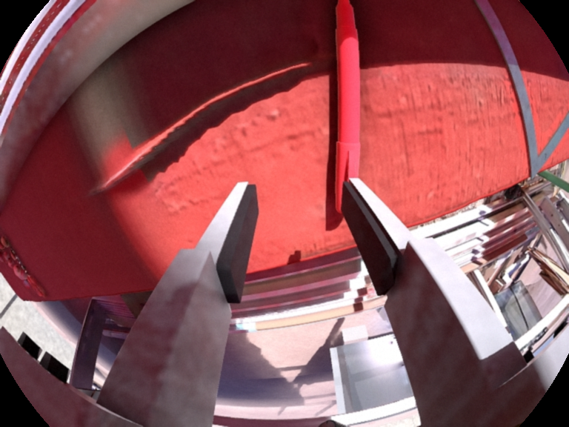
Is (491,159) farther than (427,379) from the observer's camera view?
Yes

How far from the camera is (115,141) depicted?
11.1cm

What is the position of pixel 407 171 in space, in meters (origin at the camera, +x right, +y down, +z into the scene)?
(0.078, -0.026, 0.121)

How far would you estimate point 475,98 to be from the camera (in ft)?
0.30

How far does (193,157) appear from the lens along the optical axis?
4.67 inches

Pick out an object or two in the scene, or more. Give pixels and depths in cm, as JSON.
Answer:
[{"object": "red marker pen", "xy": [350, 55], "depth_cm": 8.2}]

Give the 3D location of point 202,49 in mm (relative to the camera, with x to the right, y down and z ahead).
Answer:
(-44, -88, 89)

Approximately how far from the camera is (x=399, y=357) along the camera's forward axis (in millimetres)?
1122

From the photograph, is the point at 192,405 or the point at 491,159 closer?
the point at 192,405

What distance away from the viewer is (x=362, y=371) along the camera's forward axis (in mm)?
1124

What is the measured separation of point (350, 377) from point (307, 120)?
1.56 m

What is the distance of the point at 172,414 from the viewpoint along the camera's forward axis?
0.64 inches

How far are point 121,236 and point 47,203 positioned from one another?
121 millimetres

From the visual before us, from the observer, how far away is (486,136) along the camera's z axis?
104mm

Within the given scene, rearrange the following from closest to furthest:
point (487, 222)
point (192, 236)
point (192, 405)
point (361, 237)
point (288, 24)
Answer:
point (192, 405)
point (361, 237)
point (288, 24)
point (192, 236)
point (487, 222)

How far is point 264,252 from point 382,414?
3.115 feet

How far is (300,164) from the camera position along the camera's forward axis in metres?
0.12

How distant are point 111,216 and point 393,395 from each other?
1.60 metres
